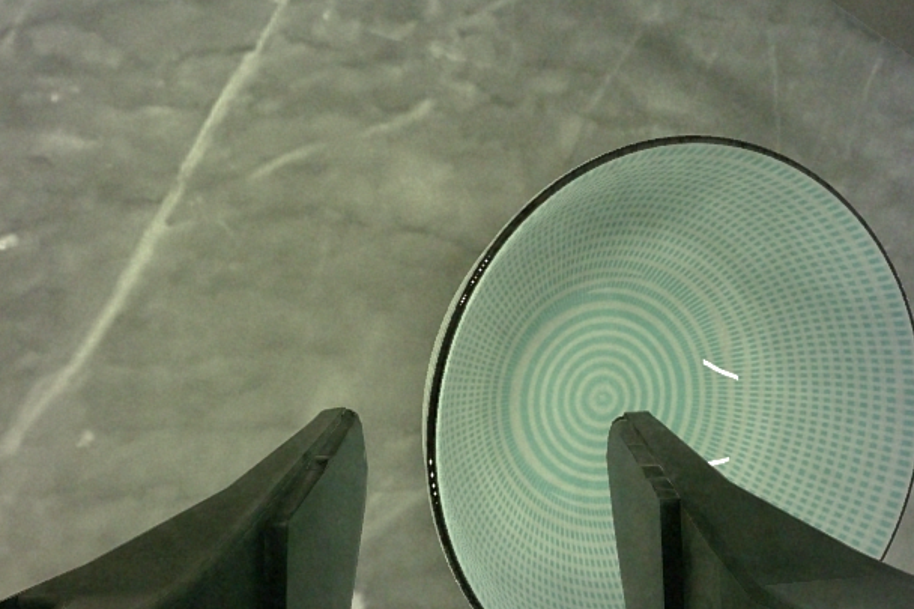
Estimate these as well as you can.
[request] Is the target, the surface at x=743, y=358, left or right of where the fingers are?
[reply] right
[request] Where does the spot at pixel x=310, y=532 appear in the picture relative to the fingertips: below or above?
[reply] below
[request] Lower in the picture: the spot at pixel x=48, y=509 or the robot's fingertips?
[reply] the spot at pixel x=48, y=509
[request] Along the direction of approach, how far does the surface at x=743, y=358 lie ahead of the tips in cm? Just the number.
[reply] 6
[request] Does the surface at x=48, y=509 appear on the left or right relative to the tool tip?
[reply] left
